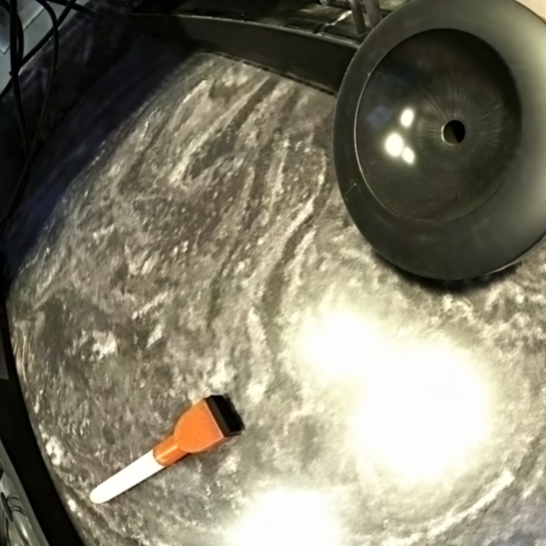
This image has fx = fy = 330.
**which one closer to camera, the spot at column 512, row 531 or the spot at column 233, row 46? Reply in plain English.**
It looks like the spot at column 512, row 531 is nearer.

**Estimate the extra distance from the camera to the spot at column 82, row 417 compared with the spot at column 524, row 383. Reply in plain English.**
My estimate is 8.6 centimeters.

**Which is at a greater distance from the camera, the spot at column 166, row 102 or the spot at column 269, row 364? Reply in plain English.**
It would be the spot at column 166, row 102.

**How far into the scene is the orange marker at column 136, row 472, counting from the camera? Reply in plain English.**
About 13.3 centimeters from the camera.

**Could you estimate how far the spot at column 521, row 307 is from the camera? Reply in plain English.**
That's 9.7 centimeters.

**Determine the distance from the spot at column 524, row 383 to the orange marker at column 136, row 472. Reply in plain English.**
I'd say 17.1 centimeters.

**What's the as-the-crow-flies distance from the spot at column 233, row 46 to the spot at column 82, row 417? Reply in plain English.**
Approximately 26.6 centimeters.

